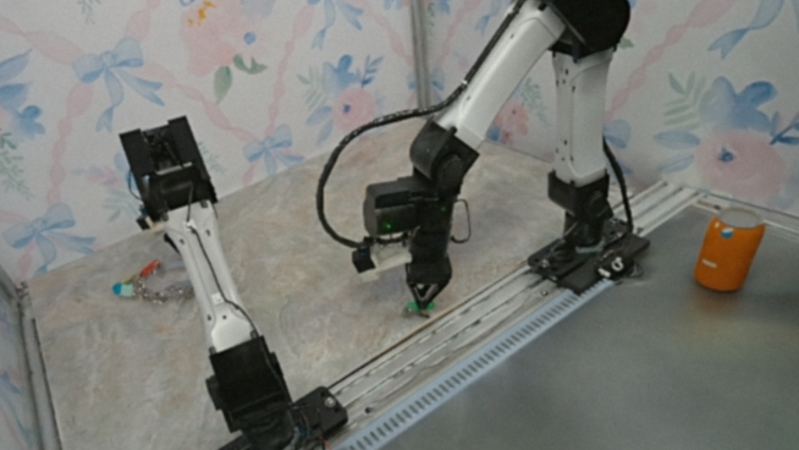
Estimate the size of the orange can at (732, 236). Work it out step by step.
Physical span ~ 12.4 cm
Edge pixels: (712, 288), (744, 207)
Span in pixels = sqrt((744 - 712)**2 + (288 - 207)**2) = 87 px
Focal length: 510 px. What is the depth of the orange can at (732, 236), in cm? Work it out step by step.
Depth = focal length * physical span / span in pixels = 510 * 12.4 / 87 = 72.7 cm
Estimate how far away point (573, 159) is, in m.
0.751
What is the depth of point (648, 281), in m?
0.814
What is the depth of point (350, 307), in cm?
88.4
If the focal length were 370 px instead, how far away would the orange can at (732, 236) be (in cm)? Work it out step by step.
Depth = focal length * physical span / span in pixels = 370 * 12.4 / 87 = 52.7 cm
